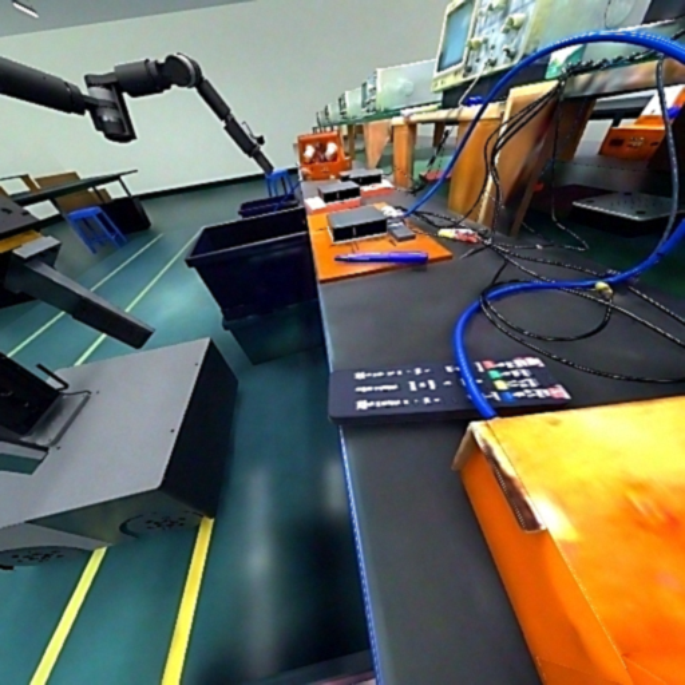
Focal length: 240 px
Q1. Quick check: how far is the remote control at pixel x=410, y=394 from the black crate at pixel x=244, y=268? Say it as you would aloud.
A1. nine hundred sixteen millimetres

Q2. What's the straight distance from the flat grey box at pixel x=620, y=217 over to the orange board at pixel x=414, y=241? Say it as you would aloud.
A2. two hundred ninety-eight millimetres

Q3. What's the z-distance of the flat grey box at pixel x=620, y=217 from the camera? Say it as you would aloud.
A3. three hundred sixty-four millimetres

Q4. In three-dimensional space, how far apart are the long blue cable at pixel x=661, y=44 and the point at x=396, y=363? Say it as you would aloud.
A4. three hundred forty-three millimetres

